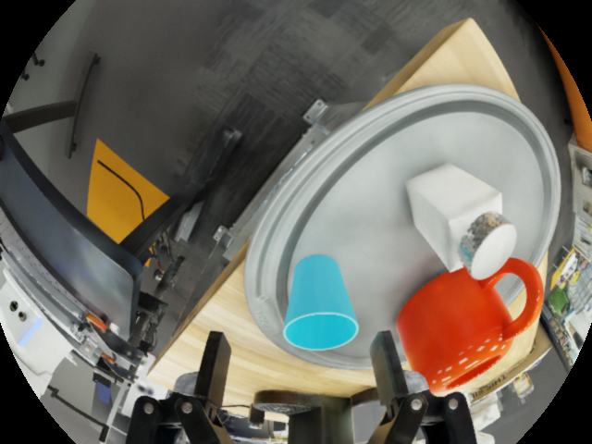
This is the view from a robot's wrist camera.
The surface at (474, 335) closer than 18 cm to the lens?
yep
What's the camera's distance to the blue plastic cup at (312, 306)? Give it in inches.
around 4 in
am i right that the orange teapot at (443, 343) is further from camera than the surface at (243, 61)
nope
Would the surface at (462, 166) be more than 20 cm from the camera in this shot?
nope
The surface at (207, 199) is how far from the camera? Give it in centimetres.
around 94 cm
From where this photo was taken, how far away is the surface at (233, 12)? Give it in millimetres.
around 529 mm
